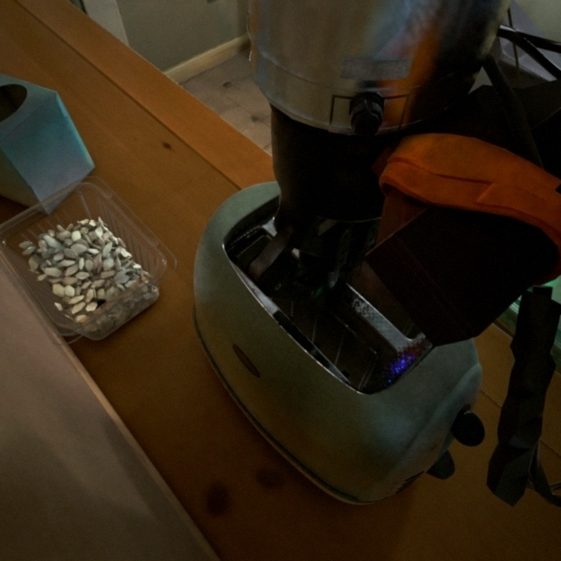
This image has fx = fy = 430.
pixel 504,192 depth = 12 cm.
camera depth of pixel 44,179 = 59 cm.
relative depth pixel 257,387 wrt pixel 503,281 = 20 cm.
